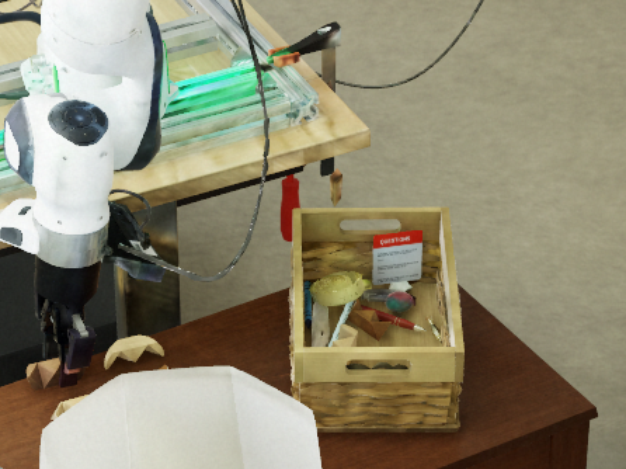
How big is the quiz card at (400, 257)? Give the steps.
Physical span ≈ 6.1 cm
Opposite edges: (373, 257), (420, 257)
Apparent span = 420 - 373 = 47 px
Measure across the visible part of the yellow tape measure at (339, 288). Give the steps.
Physical span ≈ 6.4 cm
Opposite edges: (313, 297), (362, 281)
Apparent span = sqrt((362 - 313)^2 + (297 - 281)^2) = 52 px
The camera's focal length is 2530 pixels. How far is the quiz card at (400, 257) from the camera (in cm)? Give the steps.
Depth = focal length * physical span / apparent span = 2530 * 6.1 / 47 = 328.4 cm
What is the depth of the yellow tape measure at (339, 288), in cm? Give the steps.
Depth = focal length * physical span / apparent span = 2530 * 6.4 / 52 = 311.4 cm
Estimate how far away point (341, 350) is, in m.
2.868
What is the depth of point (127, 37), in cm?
269.4
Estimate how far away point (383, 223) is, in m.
4.281
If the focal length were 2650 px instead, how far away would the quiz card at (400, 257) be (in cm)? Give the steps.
Depth = focal length * physical span / apparent span = 2650 * 6.1 / 47 = 343.9 cm
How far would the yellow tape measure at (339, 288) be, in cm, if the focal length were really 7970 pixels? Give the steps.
Depth = focal length * physical span / apparent span = 7970 * 6.4 / 52 = 980.9 cm
